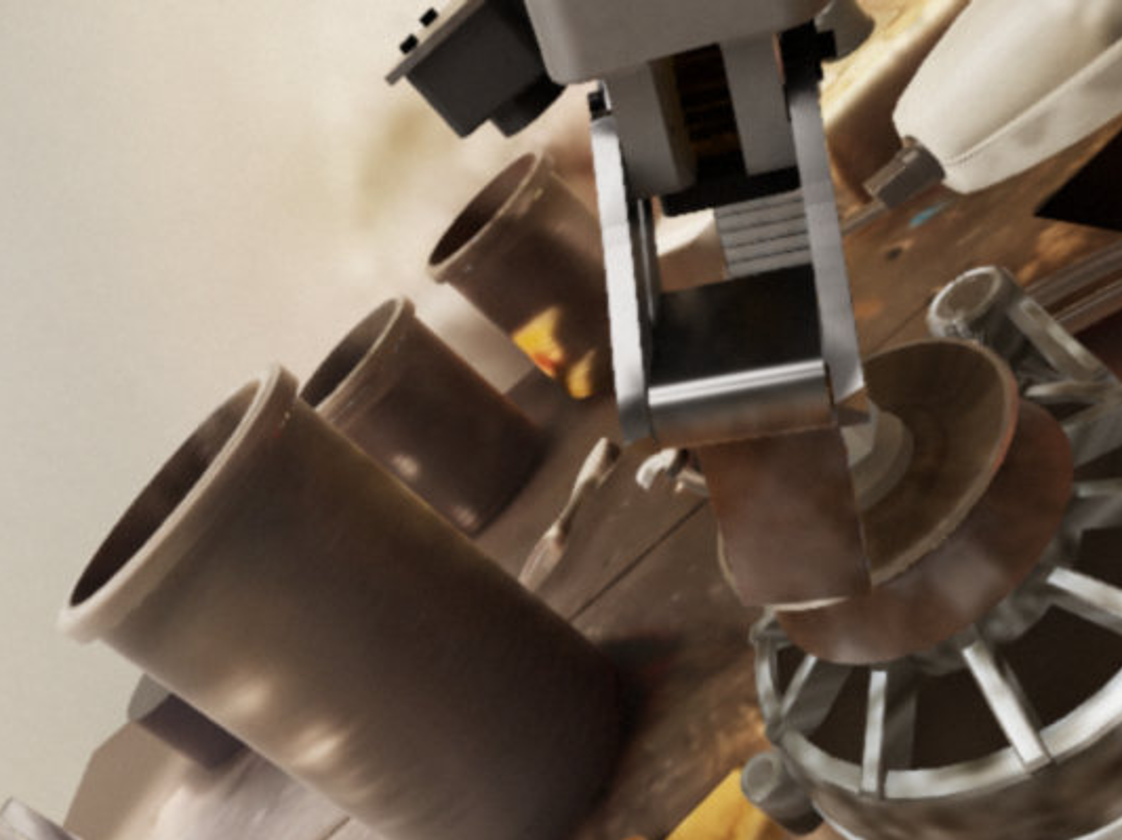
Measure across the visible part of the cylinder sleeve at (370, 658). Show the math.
Actual size ≈ 21.3 cm
Edge pixels: (148, 480), (572, 819)
Size in pixels = √((572 − 148)² + (819 − 480)²) = 543 px
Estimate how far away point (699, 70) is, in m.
0.172
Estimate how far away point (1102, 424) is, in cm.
24.3
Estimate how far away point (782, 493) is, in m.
0.188
